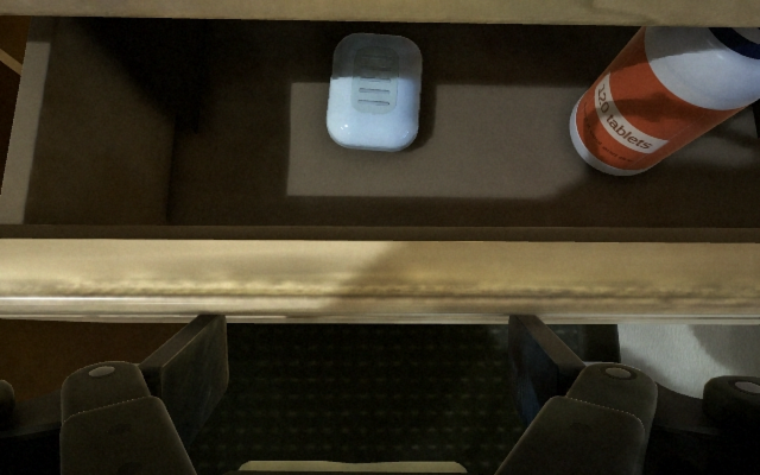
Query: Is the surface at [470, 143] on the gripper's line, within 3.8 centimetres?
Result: No
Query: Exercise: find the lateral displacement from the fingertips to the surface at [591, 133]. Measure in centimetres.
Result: Right by 10.3 centimetres
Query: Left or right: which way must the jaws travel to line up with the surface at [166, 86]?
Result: Left
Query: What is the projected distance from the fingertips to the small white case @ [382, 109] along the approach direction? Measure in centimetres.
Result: 9.5 centimetres
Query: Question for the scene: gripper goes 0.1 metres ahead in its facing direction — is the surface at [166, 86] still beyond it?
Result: No
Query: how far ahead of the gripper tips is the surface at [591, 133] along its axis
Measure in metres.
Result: 0.093 metres
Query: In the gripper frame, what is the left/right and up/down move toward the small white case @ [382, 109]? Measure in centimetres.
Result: Right by 0.5 centimetres, up by 7.7 centimetres
